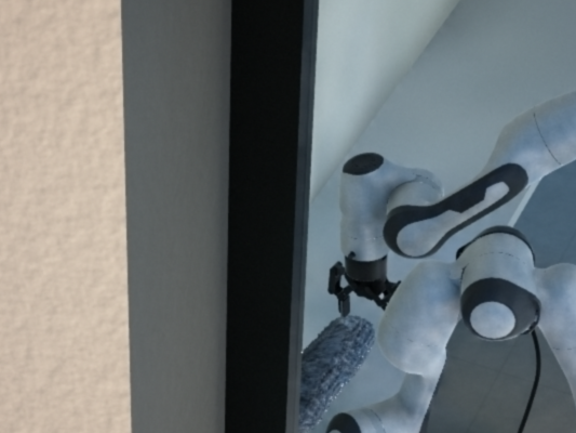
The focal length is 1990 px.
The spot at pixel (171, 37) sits 2.18 metres from the camera.
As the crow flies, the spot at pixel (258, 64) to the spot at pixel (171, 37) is 0.20 metres.
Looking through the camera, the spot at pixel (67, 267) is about 2.29 metres away.
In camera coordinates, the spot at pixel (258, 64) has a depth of 2.35 metres.
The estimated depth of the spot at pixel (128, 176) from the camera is 2.18 metres.
